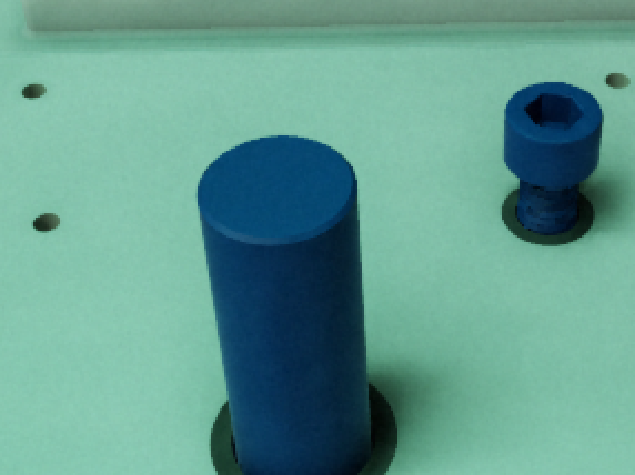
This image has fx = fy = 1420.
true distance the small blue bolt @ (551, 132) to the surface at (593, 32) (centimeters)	6.5
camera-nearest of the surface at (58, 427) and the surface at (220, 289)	surface at (220, 289)
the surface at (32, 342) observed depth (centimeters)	18.4
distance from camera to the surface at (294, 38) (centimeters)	24.2
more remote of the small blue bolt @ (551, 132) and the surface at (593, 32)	surface at (593, 32)
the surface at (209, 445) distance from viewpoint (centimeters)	17.1
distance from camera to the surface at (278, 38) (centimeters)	24.2
